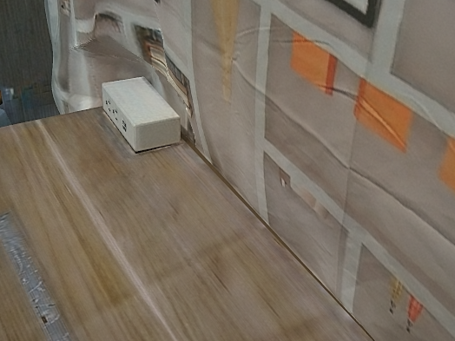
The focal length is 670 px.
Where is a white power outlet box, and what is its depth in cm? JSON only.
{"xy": [128, 101], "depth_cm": 97.3}
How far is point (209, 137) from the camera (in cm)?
89.6
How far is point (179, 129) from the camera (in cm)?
96.1
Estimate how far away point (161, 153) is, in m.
0.954
